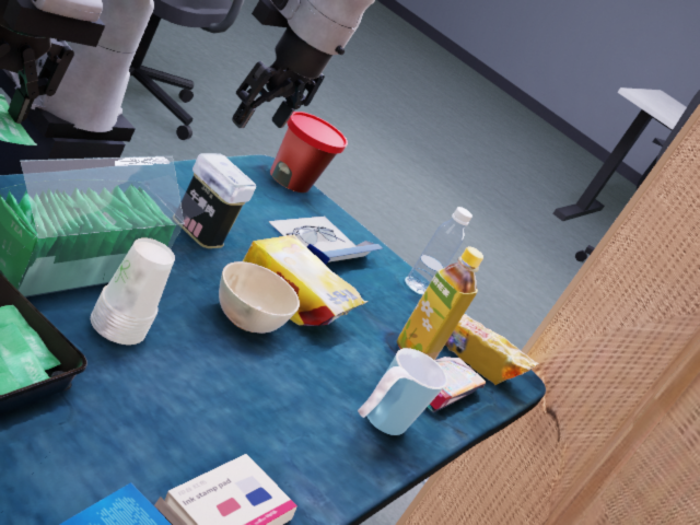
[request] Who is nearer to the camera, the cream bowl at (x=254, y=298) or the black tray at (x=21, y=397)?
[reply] The black tray.
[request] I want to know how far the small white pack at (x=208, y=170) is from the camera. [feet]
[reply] 4.8 feet from the camera.
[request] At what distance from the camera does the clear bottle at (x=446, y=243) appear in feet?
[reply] About 5.5 feet from the camera.
